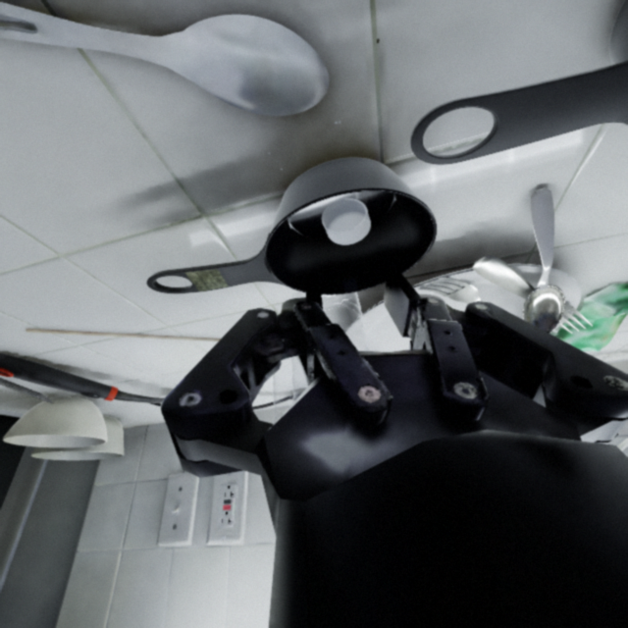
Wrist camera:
1. How far do I need to slide sideways to line up with the black round container at x=408, y=219 in centimeters?
right 3.6 centimeters
2. what is distance of the spot at x=327, y=172 to the camera
Answer in centimeters.
14.7 centimeters
3. Which way to the metal fork at x=471, y=292 from the tool tip, left or right?
right
4. What lateral and vertical jog brings the TCP onto the line toward the spot at x=327, y=172 in centimeters?
left 1.5 centimeters and up 6.0 centimeters
